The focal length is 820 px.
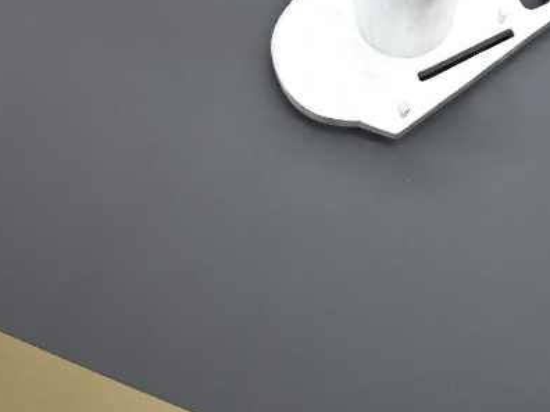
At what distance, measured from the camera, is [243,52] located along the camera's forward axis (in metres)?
0.786

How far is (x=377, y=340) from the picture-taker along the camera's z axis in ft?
2.351

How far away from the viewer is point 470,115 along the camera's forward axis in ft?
2.450

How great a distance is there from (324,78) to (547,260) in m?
0.260

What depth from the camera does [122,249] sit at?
2.493ft

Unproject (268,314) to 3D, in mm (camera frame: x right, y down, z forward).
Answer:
(-5, 94, 732)

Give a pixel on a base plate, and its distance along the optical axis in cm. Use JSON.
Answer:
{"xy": [332, 53], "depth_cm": 75.3}

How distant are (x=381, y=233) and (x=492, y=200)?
10.5 cm

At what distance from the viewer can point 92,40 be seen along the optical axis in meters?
0.806

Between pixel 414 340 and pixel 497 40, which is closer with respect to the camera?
pixel 414 340

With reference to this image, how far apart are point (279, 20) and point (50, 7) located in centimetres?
22.8

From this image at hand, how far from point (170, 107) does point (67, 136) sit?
9.8 cm

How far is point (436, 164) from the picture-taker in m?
0.741

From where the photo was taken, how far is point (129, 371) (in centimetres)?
73.7

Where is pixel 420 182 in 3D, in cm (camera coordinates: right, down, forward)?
(13.2, -2.1, 74.0)

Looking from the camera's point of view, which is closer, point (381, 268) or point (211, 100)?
point (381, 268)

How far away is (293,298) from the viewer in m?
0.732
